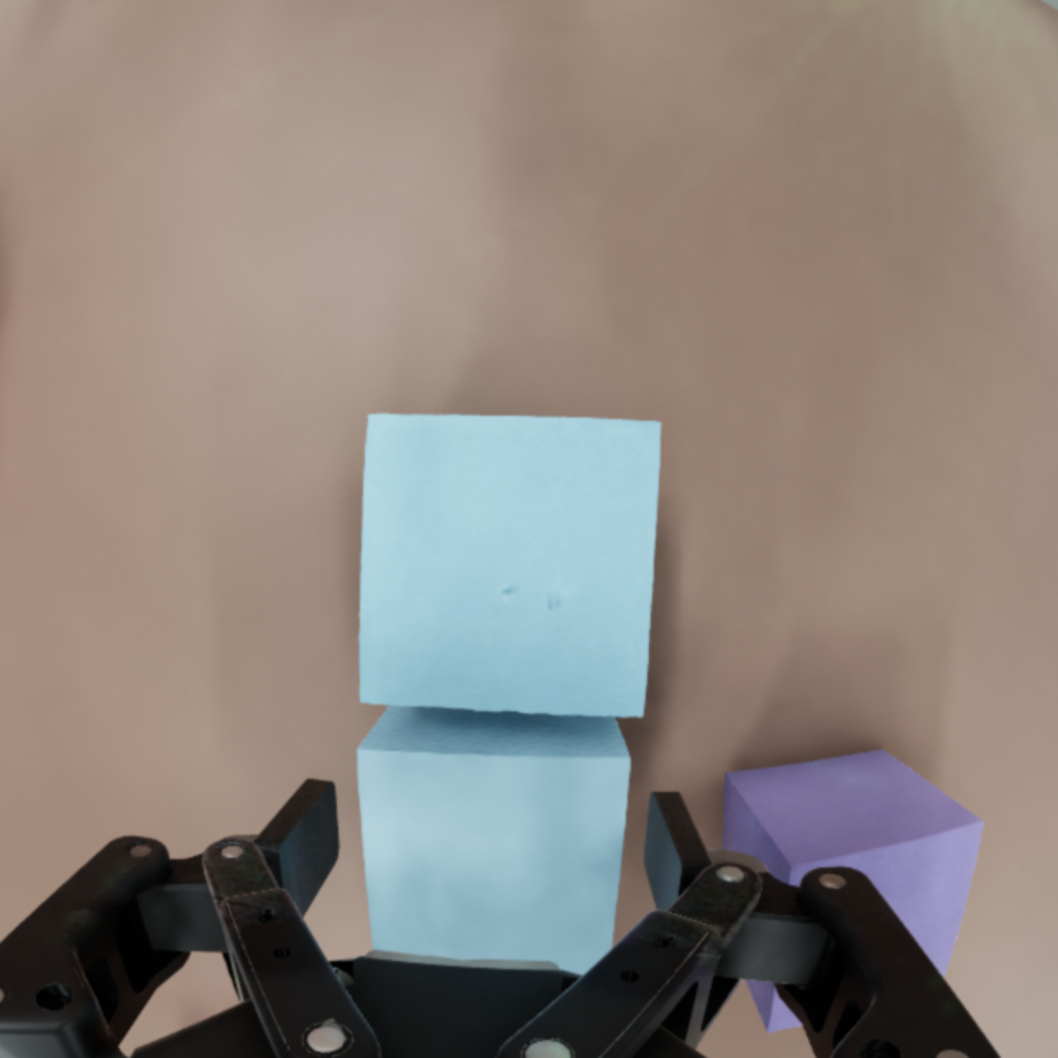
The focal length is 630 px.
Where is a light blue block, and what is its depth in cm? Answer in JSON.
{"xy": [551, 539], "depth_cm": 12.3}
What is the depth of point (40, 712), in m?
0.194
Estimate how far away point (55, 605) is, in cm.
18.8
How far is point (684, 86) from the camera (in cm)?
16.2
